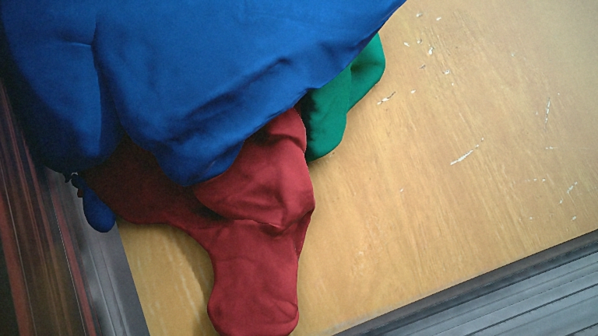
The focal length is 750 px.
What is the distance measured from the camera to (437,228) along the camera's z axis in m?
0.62

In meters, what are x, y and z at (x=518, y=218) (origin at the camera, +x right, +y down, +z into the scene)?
(0.182, 0.041, 0.617)

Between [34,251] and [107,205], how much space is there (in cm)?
12.0

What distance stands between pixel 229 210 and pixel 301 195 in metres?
0.06

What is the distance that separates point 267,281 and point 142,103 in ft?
0.56

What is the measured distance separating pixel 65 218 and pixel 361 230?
248 mm

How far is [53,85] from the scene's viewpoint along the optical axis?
0.55 metres

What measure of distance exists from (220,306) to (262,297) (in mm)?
33

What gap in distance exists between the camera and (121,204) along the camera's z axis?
622 mm

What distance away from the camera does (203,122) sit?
55.4 cm

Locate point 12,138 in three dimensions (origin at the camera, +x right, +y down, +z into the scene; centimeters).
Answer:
(-20.8, -2.2, 54.1)

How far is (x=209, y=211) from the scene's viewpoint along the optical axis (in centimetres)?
61.8

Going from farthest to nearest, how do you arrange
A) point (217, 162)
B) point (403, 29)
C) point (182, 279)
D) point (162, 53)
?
point (403, 29) > point (182, 279) > point (217, 162) > point (162, 53)

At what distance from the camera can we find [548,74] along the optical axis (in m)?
0.65

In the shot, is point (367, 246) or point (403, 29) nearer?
point (367, 246)

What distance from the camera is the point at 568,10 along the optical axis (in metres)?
0.67

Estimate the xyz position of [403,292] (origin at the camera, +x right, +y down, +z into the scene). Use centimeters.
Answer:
(8.5, 10.0, 60.4)

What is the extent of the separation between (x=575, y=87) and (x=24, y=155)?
0.46 m

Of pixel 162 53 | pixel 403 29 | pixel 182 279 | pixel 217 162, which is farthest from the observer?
pixel 403 29

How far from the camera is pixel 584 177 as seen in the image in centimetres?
62.4

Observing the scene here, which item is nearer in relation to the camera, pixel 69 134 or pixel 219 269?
pixel 69 134

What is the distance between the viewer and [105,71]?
1.803ft

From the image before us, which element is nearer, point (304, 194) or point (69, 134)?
point (69, 134)
